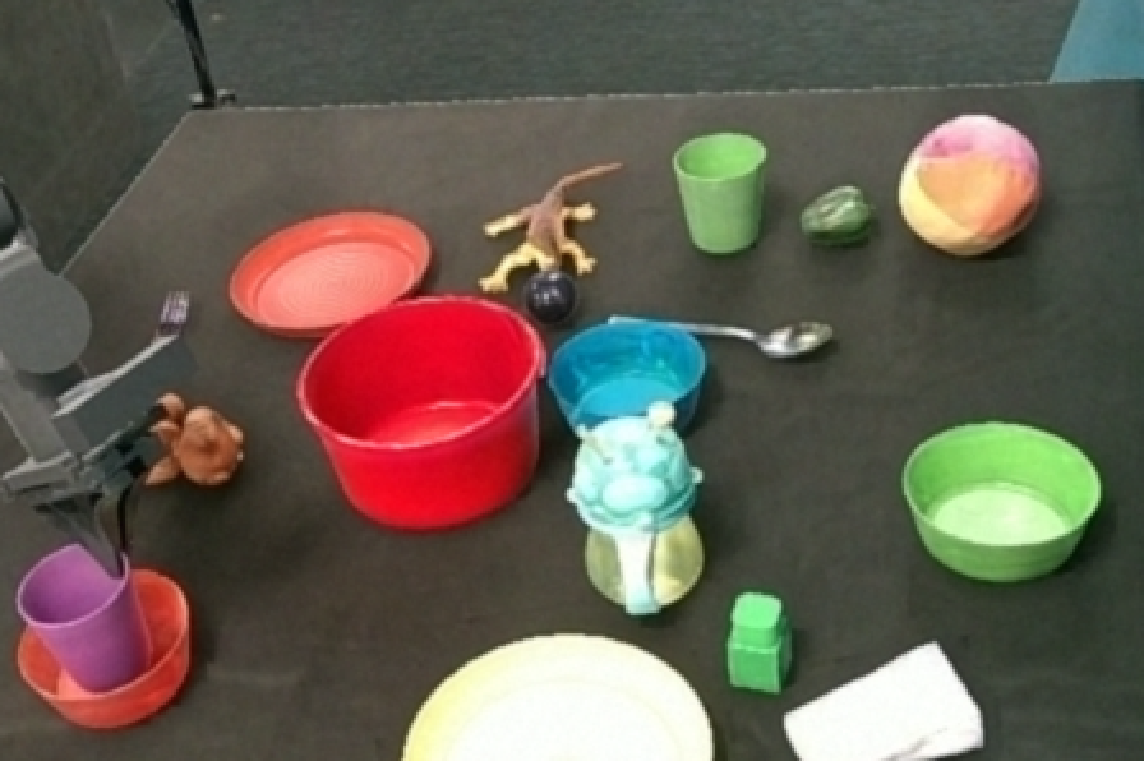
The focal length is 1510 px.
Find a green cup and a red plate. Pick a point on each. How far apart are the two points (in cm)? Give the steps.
Green cup: pixel (729, 208), depth: about 125.3 cm
Red plate: pixel (292, 269), depth: about 141.1 cm
Gap across the image: about 37.3 cm
Depth gap = 141.1 - 125.3 = 15.8 cm
Total distance = sqrt(gap across the image^2 + depth gap^2) = sqrt(37.3^2 + 15.8^2) = 40.5 cm
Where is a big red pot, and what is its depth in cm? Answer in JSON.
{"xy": [414, 389], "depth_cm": 119.7}
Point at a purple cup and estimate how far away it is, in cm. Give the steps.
Location: (60, 591)
Opposite edges: (49, 651), (134, 584)
Size in pixels = sqrt((134 - 49)^2 + (651 - 584)^2) = 108 px
Physical size: about 6.8 cm
Depth = focal length * physical size / size in pixels = 1510 * 6.8 / 108 = 95.1 cm
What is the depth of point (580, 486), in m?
0.954
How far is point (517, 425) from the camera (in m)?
1.060
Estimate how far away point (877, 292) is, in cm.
121.1
